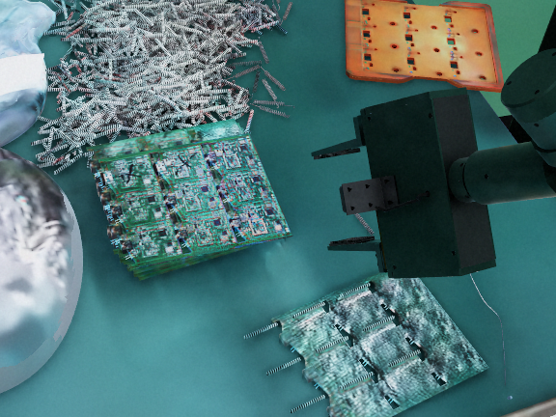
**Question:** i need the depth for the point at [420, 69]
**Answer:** 138.3 centimeters.

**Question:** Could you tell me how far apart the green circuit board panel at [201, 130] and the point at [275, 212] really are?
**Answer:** 15.3 centimeters.

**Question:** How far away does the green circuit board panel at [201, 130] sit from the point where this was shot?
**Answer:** 119.0 centimeters.

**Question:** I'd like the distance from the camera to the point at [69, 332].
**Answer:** 106.7 centimeters.

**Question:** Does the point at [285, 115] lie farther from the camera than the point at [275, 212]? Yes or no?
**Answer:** Yes.

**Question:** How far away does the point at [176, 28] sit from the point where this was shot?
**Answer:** 134.8 centimeters.

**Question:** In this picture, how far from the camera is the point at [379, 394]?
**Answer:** 104.6 centimeters.

